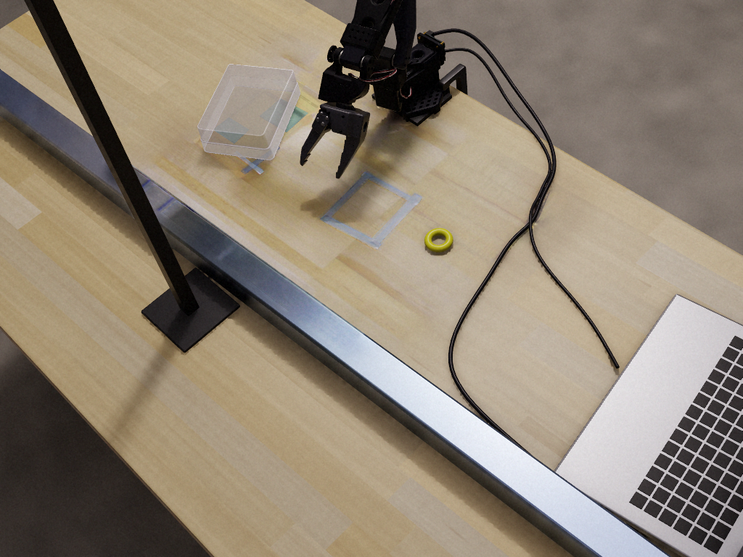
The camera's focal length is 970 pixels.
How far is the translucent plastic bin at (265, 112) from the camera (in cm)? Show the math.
True span ≈ 15.5 cm
Edges: (230, 155), (266, 67)
Span in the image = √((266 - 230)² + (155 - 67)²) = 95 px
Distance = focal length × true span / span in the image = 970 × 15.5 / 95 = 158.3 cm
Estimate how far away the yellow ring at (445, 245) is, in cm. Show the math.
True span ≈ 4.0 cm
Edges: (424, 240), (453, 240)
Span in the image = 453 - 424 = 29 px
Distance = focal length × true span / span in the image = 970 × 4.0 / 29 = 133.8 cm
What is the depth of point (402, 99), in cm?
148.7
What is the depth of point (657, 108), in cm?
253.2
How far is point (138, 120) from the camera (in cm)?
157.3
